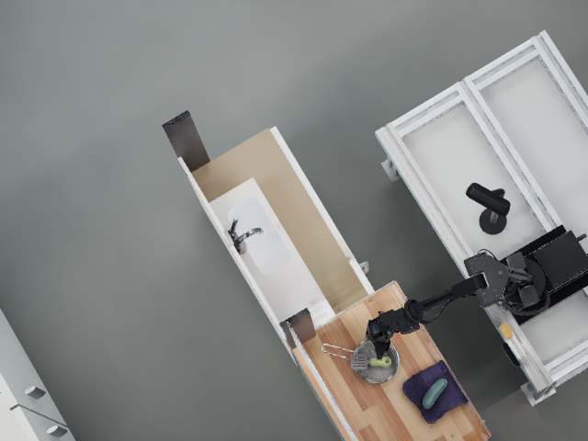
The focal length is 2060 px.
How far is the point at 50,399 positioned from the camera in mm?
4828

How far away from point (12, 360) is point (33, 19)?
964 millimetres

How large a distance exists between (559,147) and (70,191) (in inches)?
48.69

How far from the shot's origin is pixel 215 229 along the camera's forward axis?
4.965 meters

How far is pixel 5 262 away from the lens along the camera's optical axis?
497.4 cm

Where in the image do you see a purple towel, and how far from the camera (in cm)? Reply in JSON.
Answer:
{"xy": [412, 385], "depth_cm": 434.4}

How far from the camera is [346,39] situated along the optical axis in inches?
197.99

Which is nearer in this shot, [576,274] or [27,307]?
[576,274]

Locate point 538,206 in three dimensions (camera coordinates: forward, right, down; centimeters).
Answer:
(443.0, 52.7, -3.1)

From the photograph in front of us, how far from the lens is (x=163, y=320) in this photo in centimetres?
493.3

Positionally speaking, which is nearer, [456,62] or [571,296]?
[571,296]

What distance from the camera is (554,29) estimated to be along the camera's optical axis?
5010 mm

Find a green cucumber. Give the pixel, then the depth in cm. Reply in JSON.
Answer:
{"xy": [433, 390], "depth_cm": 432.0}

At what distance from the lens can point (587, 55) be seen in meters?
4.996

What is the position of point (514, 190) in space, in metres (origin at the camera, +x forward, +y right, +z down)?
(4.467, 0.478, -0.065)

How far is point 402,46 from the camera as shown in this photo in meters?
5.020

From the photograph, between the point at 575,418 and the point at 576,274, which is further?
the point at 575,418

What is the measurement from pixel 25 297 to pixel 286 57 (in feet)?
2.822

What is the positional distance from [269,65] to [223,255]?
1.580 ft
